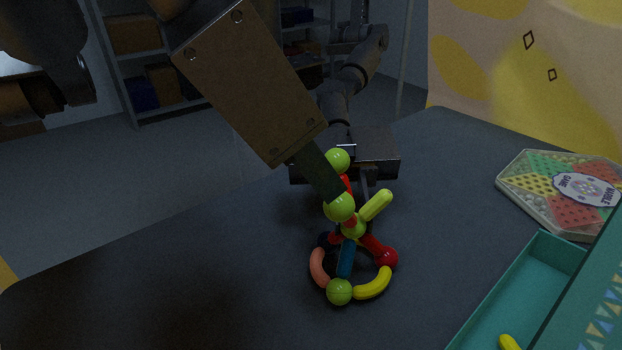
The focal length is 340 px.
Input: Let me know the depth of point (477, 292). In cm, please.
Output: Point (477, 292) sits about 45.7 centimetres away.
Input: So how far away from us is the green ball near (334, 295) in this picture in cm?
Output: Estimated at 42.6 centimetres.
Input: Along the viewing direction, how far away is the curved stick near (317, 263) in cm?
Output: That's 47.2 centimetres.
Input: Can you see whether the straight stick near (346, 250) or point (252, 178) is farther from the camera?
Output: Point (252, 178) is further.
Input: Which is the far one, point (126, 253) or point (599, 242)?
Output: Point (126, 253) is farther.
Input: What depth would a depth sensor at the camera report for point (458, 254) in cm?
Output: 51.2 centimetres, roughly.
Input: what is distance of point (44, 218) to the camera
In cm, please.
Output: Depth: 172.6 centimetres.
